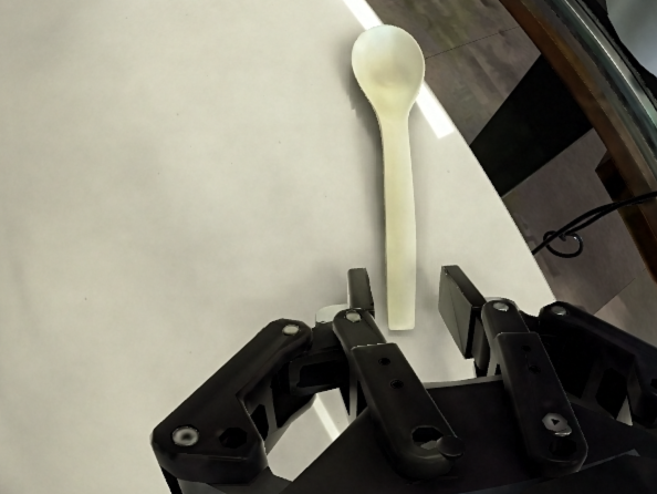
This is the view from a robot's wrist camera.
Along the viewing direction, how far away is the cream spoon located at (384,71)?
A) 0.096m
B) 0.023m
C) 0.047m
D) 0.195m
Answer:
D) 0.195m
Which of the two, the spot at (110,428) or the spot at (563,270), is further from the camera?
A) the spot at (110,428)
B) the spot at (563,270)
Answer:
B) the spot at (563,270)
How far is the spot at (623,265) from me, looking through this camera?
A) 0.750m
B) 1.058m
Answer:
B) 1.058m
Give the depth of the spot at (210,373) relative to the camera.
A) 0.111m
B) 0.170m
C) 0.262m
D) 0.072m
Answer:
B) 0.170m
